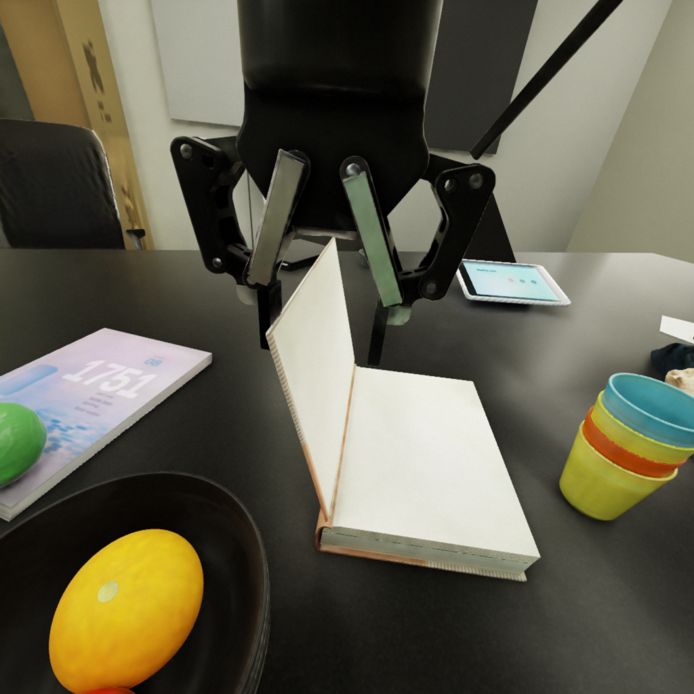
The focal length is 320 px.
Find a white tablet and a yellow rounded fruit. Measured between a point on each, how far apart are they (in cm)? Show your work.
White tablet: pixel (531, 287), depth ≈ 82.9 cm
Yellow rounded fruit: pixel (113, 604), depth ≈ 16.7 cm
Gap in the image plane ≈ 66.7 cm
Depth gap = 82.9 - 16.7 = 66.2 cm
Distance = √(gap in the image plane² + depth gap²) = √(66.7² + 66.2²) = 94.0 cm
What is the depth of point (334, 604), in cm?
25.2
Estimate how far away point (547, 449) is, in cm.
41.1
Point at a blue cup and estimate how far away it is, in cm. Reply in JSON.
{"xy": [640, 411], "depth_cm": 26.3}
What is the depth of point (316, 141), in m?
0.13
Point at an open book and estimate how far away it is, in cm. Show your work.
Pixel: (383, 483)
Opposite edges: (315, 261), (433, 567)
Size in pixels = √((433 - 315)² + (567 - 261)²) = 328 px
Real size ≈ 29.1 cm
Distance from the camera = focal length · real size / size in pixels = 320 · 29.1 / 328 = 28.4 cm
